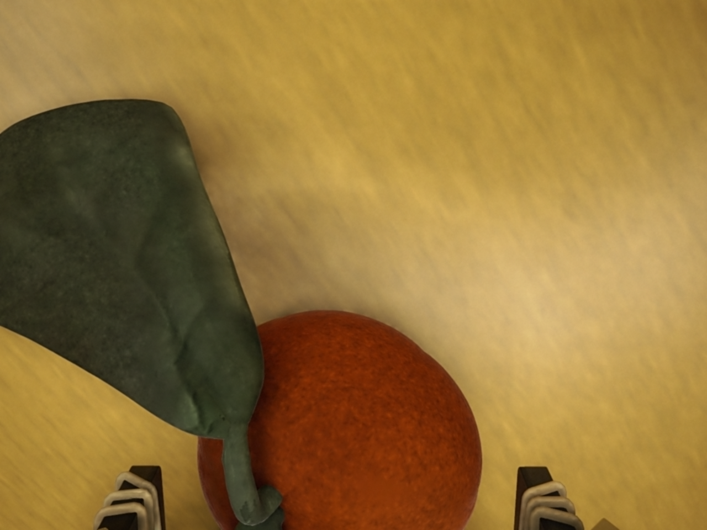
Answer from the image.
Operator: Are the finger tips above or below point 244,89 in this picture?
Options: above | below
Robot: below
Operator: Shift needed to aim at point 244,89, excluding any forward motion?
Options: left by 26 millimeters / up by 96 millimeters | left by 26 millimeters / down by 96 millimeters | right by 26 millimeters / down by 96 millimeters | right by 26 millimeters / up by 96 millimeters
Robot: left by 26 millimeters / up by 96 millimeters
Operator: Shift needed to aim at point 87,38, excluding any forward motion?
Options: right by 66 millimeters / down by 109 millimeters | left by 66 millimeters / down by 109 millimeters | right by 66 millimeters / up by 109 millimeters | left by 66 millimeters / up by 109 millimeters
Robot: left by 66 millimeters / up by 109 millimeters
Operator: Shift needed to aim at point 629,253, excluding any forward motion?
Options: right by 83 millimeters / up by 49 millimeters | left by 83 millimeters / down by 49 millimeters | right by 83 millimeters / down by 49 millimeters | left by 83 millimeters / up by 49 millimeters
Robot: right by 83 millimeters / up by 49 millimeters
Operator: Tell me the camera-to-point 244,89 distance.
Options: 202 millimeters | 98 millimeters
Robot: 202 millimeters
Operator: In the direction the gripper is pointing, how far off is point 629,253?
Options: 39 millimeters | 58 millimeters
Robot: 39 millimeters
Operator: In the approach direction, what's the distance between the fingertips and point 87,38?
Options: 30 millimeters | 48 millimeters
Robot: 30 millimeters
